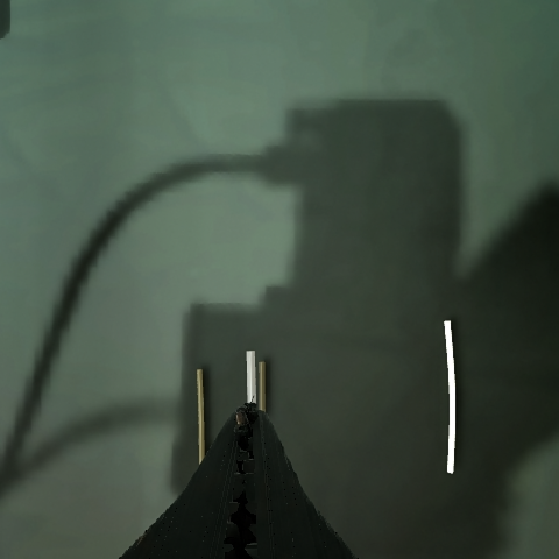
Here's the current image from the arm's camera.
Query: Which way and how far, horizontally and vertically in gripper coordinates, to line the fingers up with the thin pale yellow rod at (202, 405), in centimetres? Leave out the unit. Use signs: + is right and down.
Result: (-1.8, 3.4)
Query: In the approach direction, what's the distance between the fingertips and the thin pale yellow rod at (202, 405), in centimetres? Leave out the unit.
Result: 4.6
